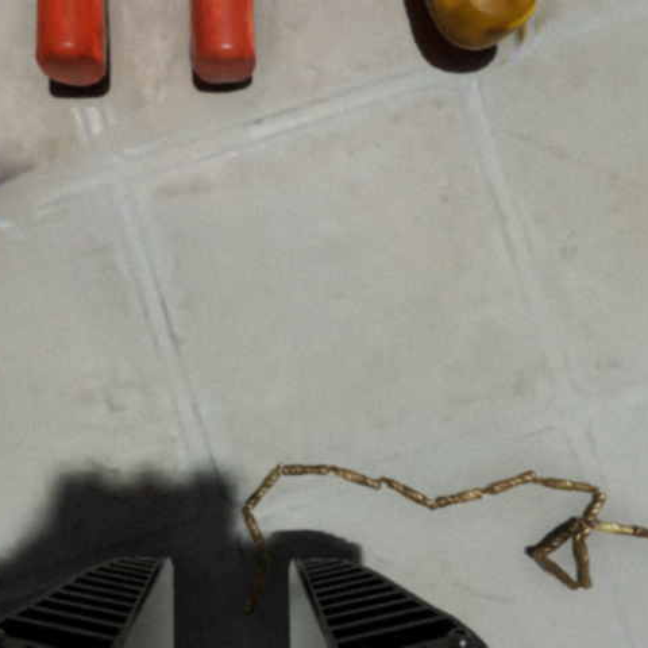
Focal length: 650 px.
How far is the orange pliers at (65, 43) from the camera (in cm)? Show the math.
Physical size ≈ 1.6 cm
Edge pixels: (35, 43), (106, 43)
Size in the image = 106 − 35 = 71 px
Depth = focal length × physical size / size in the image = 650 × 1.6 / 71 = 14.6 cm
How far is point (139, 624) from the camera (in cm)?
10.4
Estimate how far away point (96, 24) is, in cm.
14.7
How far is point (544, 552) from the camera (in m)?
0.16
